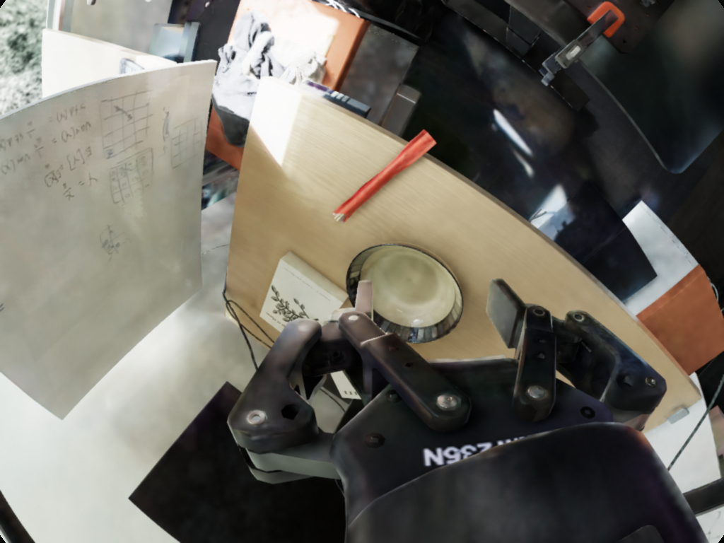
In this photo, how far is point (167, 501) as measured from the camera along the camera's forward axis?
0.403 metres

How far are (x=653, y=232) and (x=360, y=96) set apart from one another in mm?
1086

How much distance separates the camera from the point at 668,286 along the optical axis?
22.17 inches

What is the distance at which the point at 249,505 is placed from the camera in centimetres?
46.7

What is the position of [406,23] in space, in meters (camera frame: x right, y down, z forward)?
(0.141, -0.779, 0.745)

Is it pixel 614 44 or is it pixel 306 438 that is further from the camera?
pixel 614 44

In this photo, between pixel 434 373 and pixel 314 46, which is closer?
pixel 434 373

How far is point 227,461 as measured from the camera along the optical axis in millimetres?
514

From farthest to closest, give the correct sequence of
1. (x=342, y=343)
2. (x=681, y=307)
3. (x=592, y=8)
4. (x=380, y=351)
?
(x=681, y=307), (x=592, y=8), (x=342, y=343), (x=380, y=351)

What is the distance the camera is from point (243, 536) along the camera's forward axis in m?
0.416

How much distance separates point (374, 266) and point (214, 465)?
0.523 meters

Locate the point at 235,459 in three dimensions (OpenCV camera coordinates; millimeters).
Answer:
(-265, 392, 524)

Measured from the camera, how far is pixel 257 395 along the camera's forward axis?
3.13 inches

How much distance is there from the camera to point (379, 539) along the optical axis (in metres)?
0.036

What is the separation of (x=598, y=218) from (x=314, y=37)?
0.957 metres

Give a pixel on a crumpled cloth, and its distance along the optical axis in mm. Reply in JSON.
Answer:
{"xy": [310, 59], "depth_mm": 611}

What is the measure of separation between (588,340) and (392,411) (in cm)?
8.6

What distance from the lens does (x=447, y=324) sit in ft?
1.646
